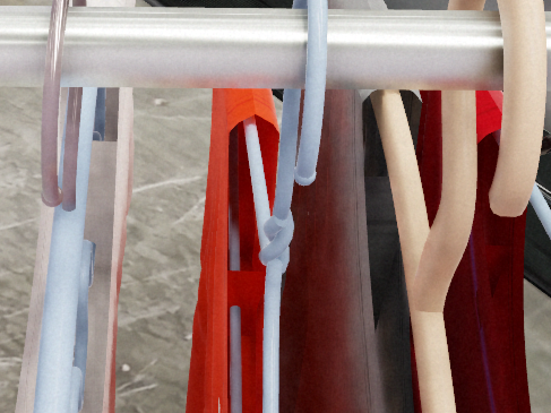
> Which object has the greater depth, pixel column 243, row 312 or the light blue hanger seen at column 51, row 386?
Pixel column 243, row 312
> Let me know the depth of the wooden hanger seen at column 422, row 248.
37 centimetres
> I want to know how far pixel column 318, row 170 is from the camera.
52 centimetres
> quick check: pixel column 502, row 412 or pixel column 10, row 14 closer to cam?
Pixel column 10, row 14
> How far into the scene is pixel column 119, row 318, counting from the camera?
90 centimetres
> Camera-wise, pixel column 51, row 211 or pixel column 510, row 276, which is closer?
Pixel column 51, row 211
